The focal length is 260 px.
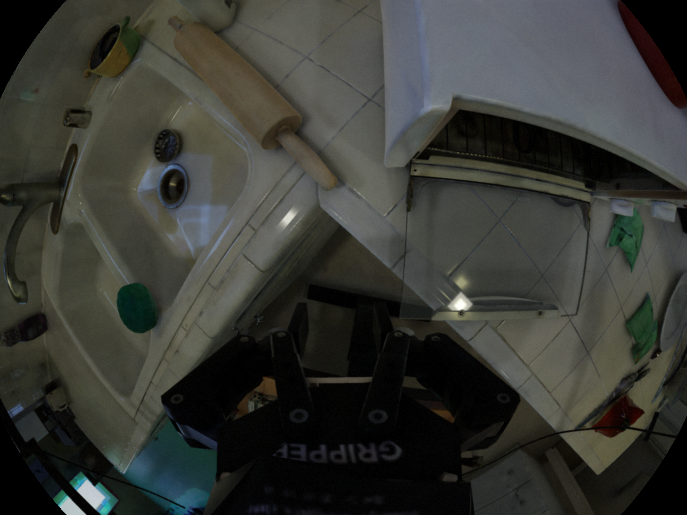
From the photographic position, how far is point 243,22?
0.885ft

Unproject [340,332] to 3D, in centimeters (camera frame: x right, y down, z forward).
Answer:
(-1.6, 39.4, 133.5)

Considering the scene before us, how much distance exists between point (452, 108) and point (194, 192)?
0.60m

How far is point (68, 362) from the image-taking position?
50.5cm

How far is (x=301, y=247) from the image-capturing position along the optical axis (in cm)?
55.4

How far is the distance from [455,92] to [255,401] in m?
0.62

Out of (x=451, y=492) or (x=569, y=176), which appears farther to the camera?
(x=569, y=176)

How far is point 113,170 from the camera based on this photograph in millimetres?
451

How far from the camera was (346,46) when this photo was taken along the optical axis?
268mm

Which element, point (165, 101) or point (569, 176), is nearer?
point (569, 176)

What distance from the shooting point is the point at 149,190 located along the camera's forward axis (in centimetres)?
54.9

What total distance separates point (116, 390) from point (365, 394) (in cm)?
83.6

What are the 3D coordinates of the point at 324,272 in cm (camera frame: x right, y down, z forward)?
(-9.4, 7.3, 128.3)

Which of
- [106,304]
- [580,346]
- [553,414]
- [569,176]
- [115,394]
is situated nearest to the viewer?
[569,176]

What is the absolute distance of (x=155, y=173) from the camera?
53.8cm

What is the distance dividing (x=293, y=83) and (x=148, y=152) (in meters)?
0.51

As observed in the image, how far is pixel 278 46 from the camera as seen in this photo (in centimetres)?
27.6

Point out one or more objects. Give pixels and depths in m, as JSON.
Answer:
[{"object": "wooden rolling pin", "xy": [251, 88], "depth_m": 0.241}, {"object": "sink strainer", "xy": [167, 152], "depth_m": 0.523}, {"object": "yellow green container", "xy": [118, 65], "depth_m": 0.269}, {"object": "oven rack", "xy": [570, 173], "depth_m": 0.201}, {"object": "green packet", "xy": [626, 236], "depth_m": 0.243}, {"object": "green scrubber", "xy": [131, 310], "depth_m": 0.366}]
